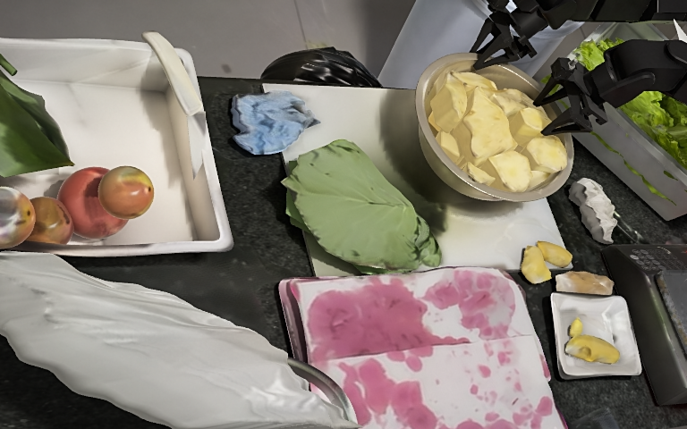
How much is the width of the collard leaf at 348,177? Use feet.
0.8
What's the range from the camera to the white plastic lettuce tray at 641,144? Use feet.
5.0
